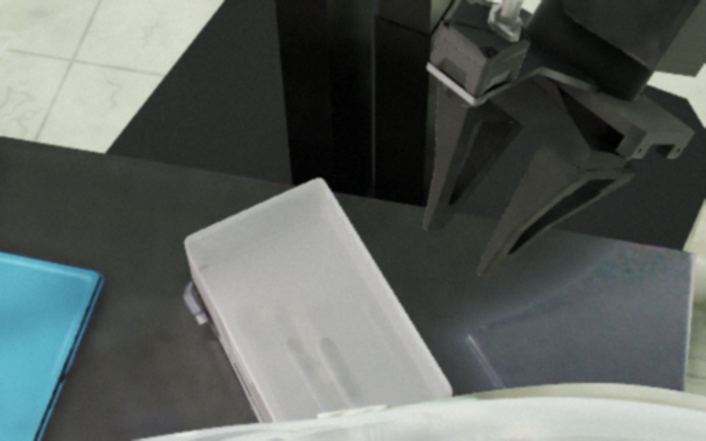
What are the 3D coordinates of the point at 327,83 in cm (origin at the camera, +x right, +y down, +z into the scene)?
(-2.3, -12.1, 111.3)

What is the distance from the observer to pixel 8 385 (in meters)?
0.70

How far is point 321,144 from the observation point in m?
1.19

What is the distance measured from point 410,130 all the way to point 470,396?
1.943ft

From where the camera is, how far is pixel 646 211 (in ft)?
4.35

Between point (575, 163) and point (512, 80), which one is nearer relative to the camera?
point (512, 80)

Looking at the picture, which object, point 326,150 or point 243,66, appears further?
point 243,66

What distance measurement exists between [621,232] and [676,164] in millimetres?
112

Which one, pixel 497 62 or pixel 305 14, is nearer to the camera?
pixel 497 62

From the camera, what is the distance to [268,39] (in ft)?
4.83

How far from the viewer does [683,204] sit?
133.1 centimetres

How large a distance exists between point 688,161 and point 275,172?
44.7 centimetres

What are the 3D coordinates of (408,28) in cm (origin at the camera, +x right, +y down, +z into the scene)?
(4.5, -15.4, 100.6)

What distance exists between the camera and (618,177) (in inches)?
21.47

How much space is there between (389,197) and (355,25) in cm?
18.1

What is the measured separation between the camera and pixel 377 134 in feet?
3.73

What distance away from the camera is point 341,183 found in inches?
49.39

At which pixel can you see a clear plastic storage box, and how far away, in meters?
(257, 268), 0.690 meters
